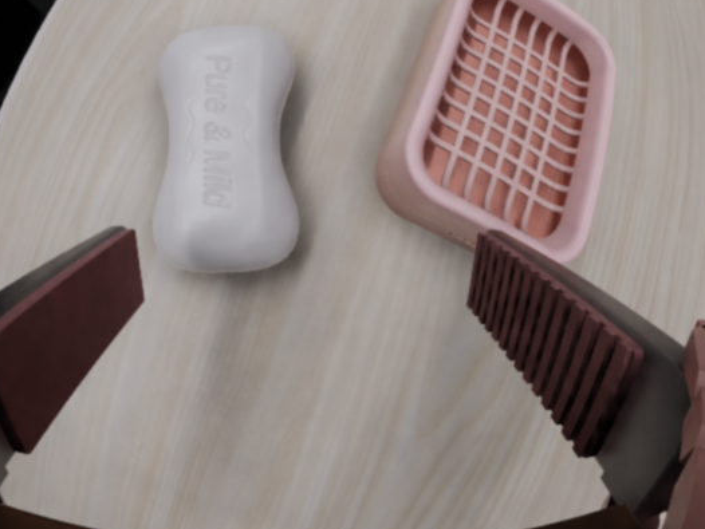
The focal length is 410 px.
The range from the camera to the pink soap dish at pixel (x=503, y=122) is 6.7in.
The distance from the spot at pixel (x=312, y=98) to the pink soap dish at pixel (x=503, y=122) is 3.3in.
The picture puts the spot at pixel (x=312, y=98) at a depth of 6.1in.
From the viewpoint of this photo, the spot at pixel (x=28, y=210) is 5.2in away.
The picture puts the spot at pixel (x=207, y=374) at a depth of 5.8in.
The distance from the camera to the spot at pixel (x=190, y=439) is 5.8in.
